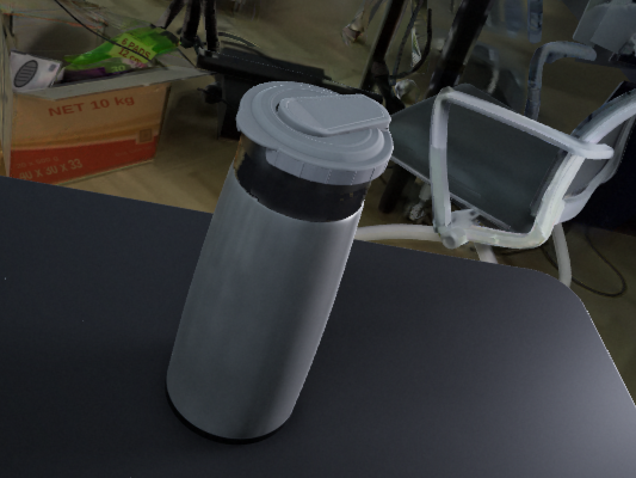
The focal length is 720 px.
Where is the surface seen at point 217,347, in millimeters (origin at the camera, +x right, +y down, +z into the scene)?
(-62, 66, 445)

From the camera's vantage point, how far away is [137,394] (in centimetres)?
50.7

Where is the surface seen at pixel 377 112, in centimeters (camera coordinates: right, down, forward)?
(3.4, -7.1, 40.9)

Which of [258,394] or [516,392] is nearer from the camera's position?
[258,394]

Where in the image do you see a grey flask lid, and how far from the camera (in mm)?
(331, 148), 368 mm

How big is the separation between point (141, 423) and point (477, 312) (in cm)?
33.9

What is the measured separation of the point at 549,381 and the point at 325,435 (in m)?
0.231

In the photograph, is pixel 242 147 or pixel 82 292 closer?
pixel 242 147

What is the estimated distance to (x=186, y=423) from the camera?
495mm

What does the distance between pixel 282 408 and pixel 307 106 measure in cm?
21.2

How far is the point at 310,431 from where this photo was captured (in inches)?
20.66

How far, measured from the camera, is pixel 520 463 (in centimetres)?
55.8

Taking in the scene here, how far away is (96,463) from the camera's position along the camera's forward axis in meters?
0.459

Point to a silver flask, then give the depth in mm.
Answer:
[254, 392], 463 mm

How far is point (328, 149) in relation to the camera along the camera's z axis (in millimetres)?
366

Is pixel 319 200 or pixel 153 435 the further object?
pixel 153 435

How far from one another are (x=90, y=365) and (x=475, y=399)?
307 millimetres

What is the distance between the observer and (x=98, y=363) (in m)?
0.518

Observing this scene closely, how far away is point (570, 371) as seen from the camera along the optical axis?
0.659m
